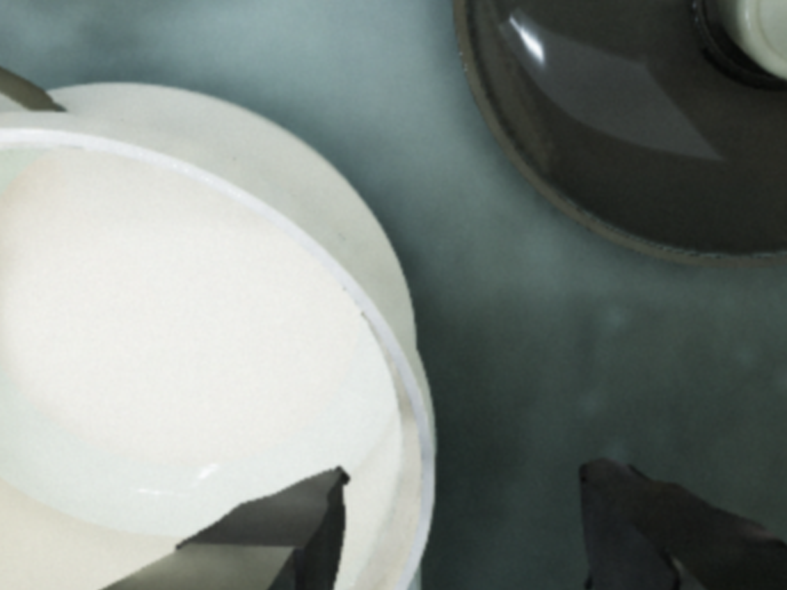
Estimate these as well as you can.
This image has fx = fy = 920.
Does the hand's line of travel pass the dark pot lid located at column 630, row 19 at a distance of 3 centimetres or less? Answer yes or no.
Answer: No
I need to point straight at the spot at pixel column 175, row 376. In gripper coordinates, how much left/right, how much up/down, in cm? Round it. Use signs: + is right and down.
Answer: -6, 2
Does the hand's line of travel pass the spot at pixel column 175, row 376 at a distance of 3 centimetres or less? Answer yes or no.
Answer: No
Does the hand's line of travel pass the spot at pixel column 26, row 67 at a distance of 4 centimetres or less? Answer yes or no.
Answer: No
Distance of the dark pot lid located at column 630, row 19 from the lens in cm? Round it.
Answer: 16
